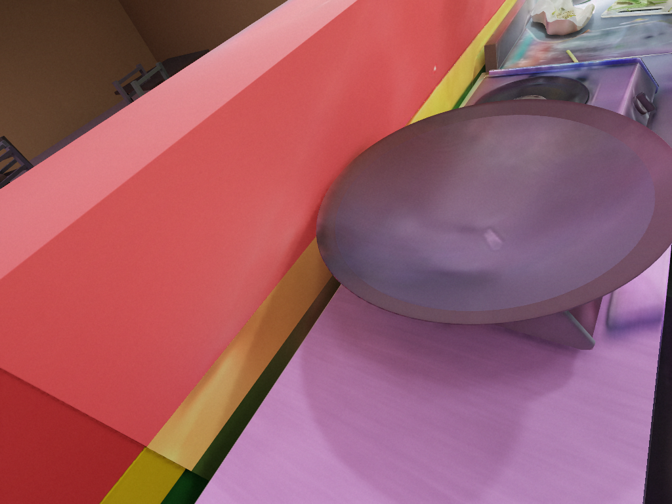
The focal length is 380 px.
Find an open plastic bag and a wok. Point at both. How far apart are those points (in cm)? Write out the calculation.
Open plastic bag: pixel (540, 15), depth: about 129.4 cm
Wok: pixel (415, 237), depth: about 64.6 cm
Gap across the image: about 96.4 cm
Depth gap = 129.4 - 64.6 = 64.8 cm
Straight-line distance = sqrt(gap across the image^2 + depth gap^2) = sqrt(96.4^2 + 64.8^2) = 116.2 cm
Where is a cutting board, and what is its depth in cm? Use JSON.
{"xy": [668, 5], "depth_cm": 112.7}
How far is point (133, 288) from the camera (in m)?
0.470
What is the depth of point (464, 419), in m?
0.529
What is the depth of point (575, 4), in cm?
137.4
